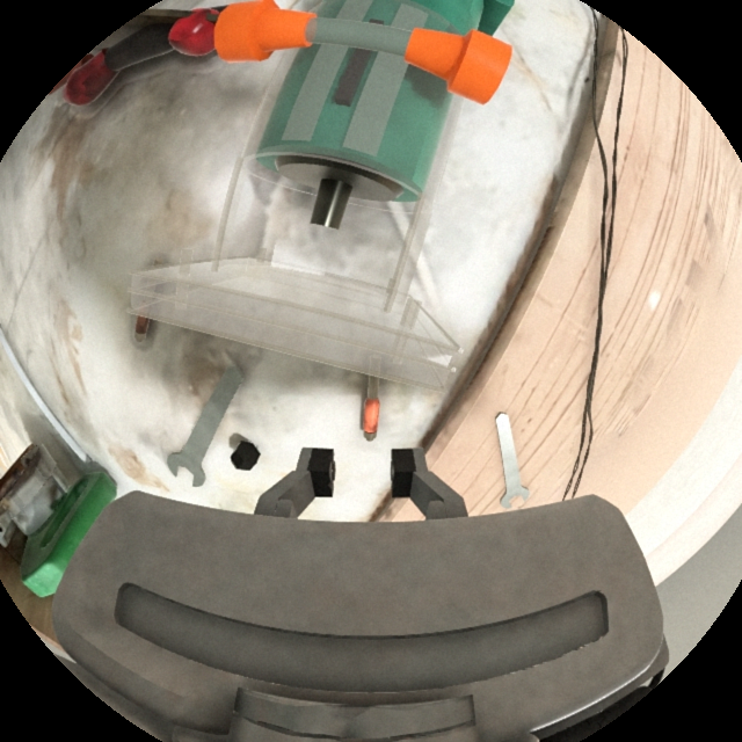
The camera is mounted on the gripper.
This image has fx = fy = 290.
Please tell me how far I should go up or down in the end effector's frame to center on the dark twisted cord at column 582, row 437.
down by 2.1 cm
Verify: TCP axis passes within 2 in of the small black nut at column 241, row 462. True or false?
false
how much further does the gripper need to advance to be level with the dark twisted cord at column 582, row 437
2.7 cm
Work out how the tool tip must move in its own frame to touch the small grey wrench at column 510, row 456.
right by 9.7 cm / down by 3.2 cm / forward by 2.8 cm
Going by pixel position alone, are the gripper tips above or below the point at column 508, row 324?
below
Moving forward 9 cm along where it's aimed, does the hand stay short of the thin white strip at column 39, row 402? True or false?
false
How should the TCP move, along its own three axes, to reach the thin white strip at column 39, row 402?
left by 39.6 cm / down by 2.1 cm / forward by 4.8 cm
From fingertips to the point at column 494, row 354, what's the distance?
9.1 cm
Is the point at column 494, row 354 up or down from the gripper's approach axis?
up
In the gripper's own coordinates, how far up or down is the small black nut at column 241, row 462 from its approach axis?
down by 3.8 cm
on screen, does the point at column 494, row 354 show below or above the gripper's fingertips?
above
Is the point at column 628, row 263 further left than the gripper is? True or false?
false
